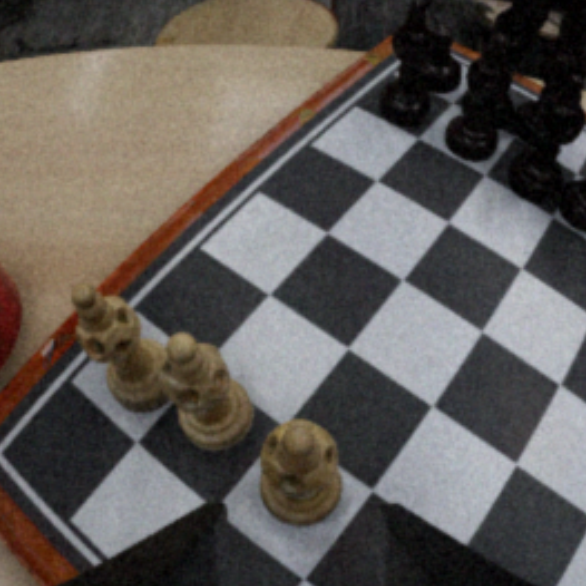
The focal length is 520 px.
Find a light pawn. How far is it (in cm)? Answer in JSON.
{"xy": [299, 502], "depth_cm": 16.5}
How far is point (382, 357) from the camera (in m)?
0.202
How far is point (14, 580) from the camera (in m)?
0.182
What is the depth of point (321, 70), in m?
0.306
